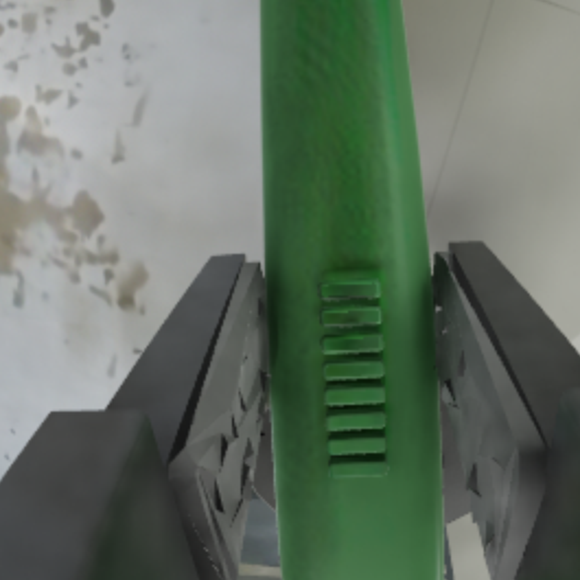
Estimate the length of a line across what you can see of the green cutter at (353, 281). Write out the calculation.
Physical size ~ 1.9 cm
Edges: (264, 285), (431, 278)
Size in the image = sqrt((431 - 264)**2 + (285 - 278)**2) = 167 px
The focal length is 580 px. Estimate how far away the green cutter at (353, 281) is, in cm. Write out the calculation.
Depth = focal length * physical size / size in the image = 580 * 1.9 / 167 = 6.6 cm
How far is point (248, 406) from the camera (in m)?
0.056
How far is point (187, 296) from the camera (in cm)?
6.1
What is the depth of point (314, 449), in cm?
6.8
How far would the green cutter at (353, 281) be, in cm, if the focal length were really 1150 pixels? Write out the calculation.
Depth = focal length * physical size / size in the image = 1150 * 1.9 / 167 = 13.1 cm
